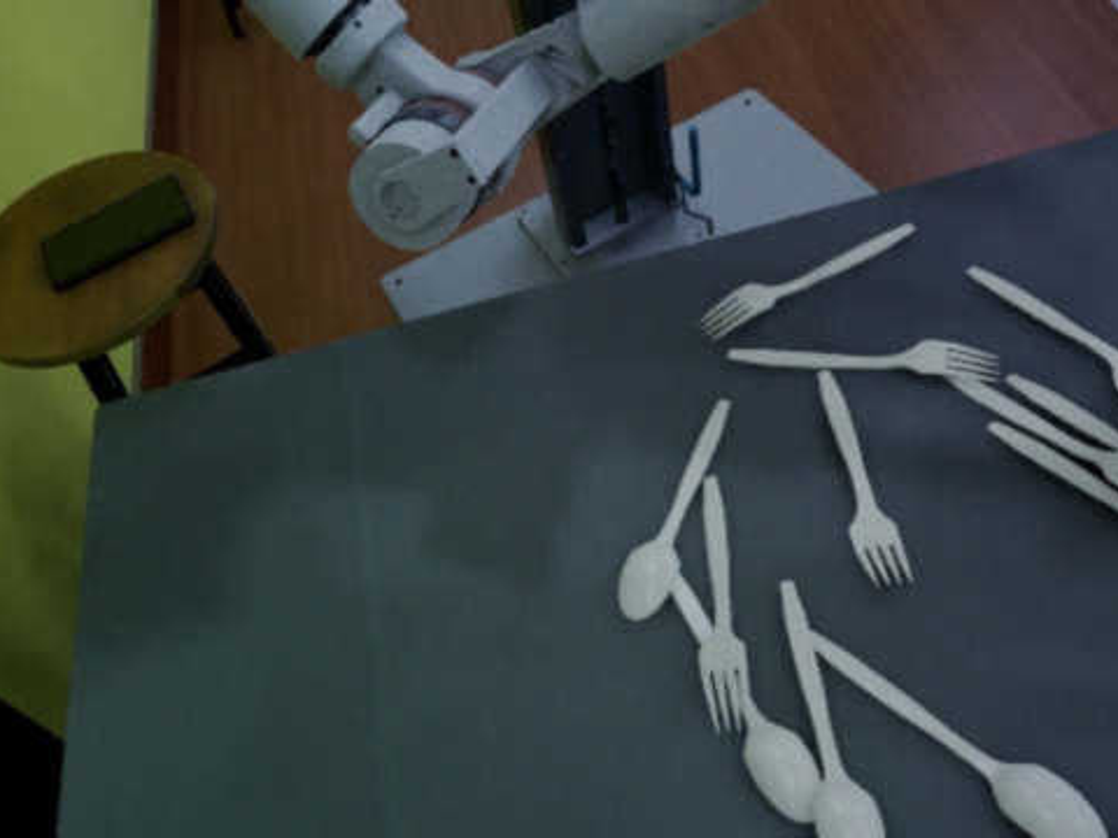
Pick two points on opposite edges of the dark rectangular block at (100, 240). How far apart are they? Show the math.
Physical size: about 16.8 cm
Opposite edges: (45, 269), (188, 196)
Size in pixels = sqrt((188 - 45)^2 + (269 - 196)^2) = 161 px
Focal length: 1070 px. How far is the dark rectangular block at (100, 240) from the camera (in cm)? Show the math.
Distance = focal length * physical size / size in pixels = 1070 * 16.8 / 161 = 111.7 cm
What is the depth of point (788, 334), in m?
0.75
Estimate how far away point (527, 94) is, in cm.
60.3
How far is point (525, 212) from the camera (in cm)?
136.7
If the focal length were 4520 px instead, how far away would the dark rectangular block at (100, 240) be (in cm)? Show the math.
Distance = focal length * physical size / size in pixels = 4520 * 16.8 / 161 = 471.7 cm
